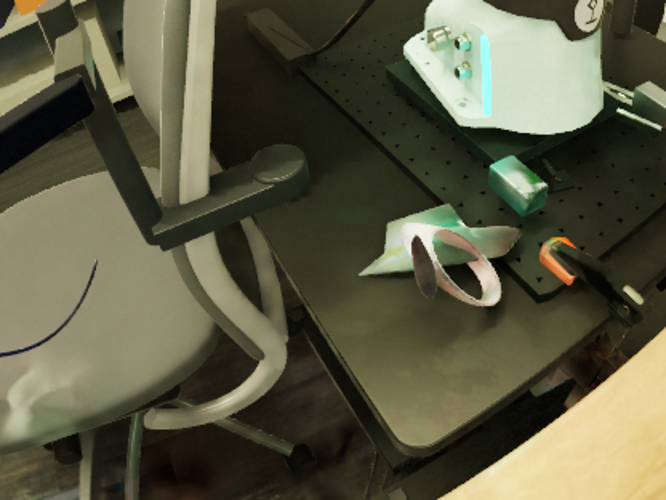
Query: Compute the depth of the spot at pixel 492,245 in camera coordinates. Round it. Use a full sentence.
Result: The z-distance from the camera to the spot at pixel 492,245 is 40 cm.
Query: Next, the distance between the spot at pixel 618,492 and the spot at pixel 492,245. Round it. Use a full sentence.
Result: The 3D distance between the spot at pixel 618,492 and the spot at pixel 492,245 comes to 21 cm.
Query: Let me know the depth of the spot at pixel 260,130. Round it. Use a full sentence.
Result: The distance between the camera and the spot at pixel 260,130 comes out to 59 cm.
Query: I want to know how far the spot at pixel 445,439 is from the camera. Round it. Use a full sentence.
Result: The depth of the spot at pixel 445,439 is 34 cm.
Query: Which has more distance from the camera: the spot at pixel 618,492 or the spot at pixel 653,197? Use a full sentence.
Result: Between the spot at pixel 653,197 and the spot at pixel 618,492, the greater distance from the camera belongs to the spot at pixel 653,197.
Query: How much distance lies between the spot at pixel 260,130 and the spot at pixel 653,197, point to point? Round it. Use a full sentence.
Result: In the real scene, the spot at pixel 260,130 and the spot at pixel 653,197 are separated by 42 cm, point to point.
